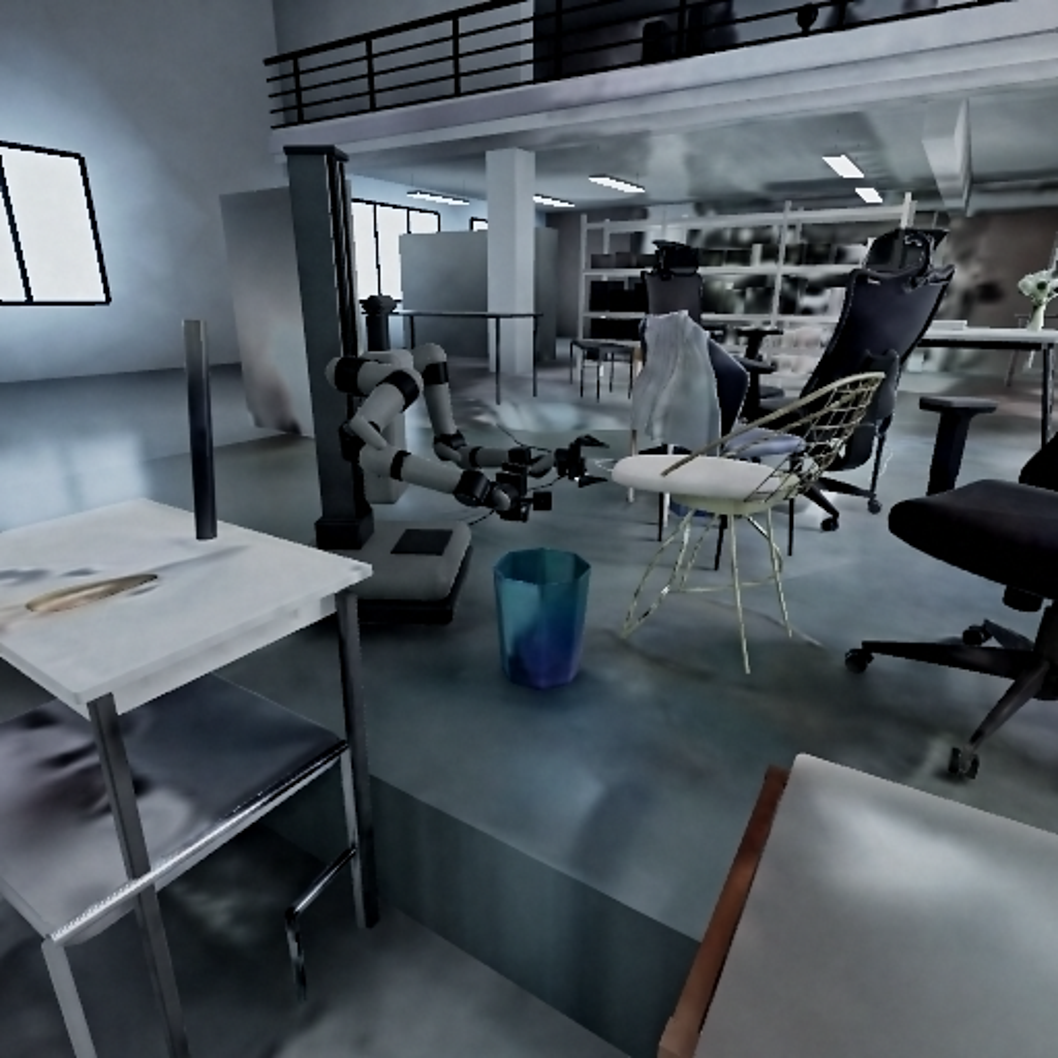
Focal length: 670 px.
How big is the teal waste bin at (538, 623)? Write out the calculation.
Real span: about 35.5 cm
Edges: (541, 548), (541, 689)
Span in pixels = 689 - 548 = 141 px
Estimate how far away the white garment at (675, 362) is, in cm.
205.6
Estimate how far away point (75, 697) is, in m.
0.78
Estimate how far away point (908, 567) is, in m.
2.35
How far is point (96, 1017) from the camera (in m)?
1.19
